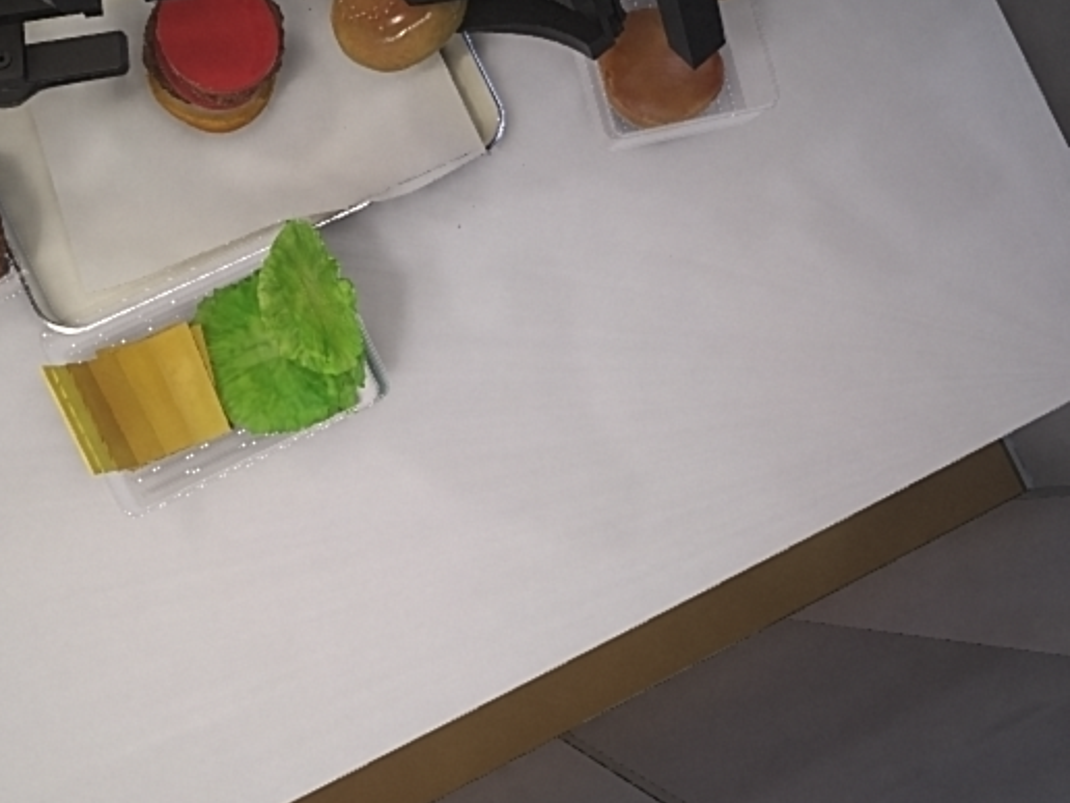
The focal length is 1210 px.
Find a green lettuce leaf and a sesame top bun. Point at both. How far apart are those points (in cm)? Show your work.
Green lettuce leaf: at (285, 297), depth: about 83.5 cm
Sesame top bun: at (386, 34), depth: about 77.3 cm
Gap in the image plane: about 17.6 cm
Depth gap = 83.5 - 77.3 = 6.2 cm
Straight-line distance = sqrt(gap in the image plane^2 + depth gap^2) = sqrt(17.6^2 + 6.2^2) = 18.7 cm
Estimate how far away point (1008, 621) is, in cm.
130.3
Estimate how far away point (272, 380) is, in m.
0.843
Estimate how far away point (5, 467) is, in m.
0.853
